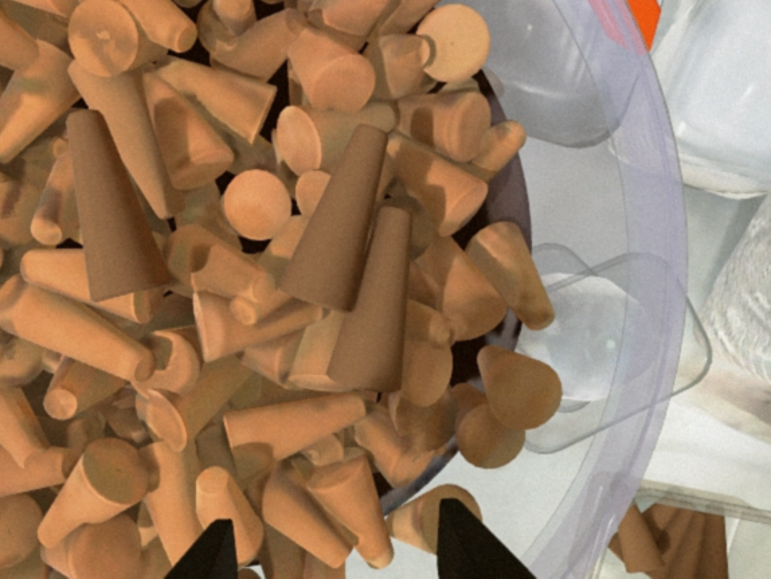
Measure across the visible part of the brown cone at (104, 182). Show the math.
Real span ≈ 4.0 cm
Edges: (87, 110), (131, 292)
Apparent span = √((131 - 87)² + (292 - 110)²) = 187 px
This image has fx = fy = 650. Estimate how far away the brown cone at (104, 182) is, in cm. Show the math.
Distance = focal length × real span / apparent span = 650 × 4.0 / 187 = 13.9 cm
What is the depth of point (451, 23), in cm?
14.8
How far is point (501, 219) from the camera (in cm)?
18.4
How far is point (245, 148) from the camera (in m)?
0.176
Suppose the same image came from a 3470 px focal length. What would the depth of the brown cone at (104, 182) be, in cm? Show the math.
Distance = focal length × real span / apparent span = 3470 × 4.0 / 187 = 74.2 cm
